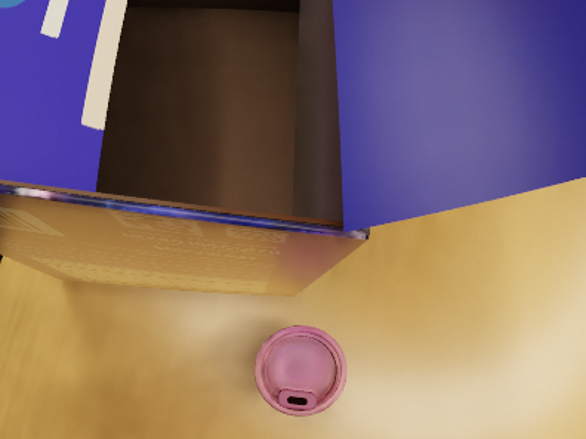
- closer one? point (357, 189) / point (444, 377)
- In this photo, of point (357, 189) and point (444, 377), the one closer to the camera is point (357, 189).
- depth from camera for point (503, 123)
- Point (503, 123) lies at roughly 104 mm from the camera.
- What's the 3D distance point (444, 377) to point (8, 64)?
- Measured point to point, point (444, 377) and point (8, 64) are 315 mm apart.
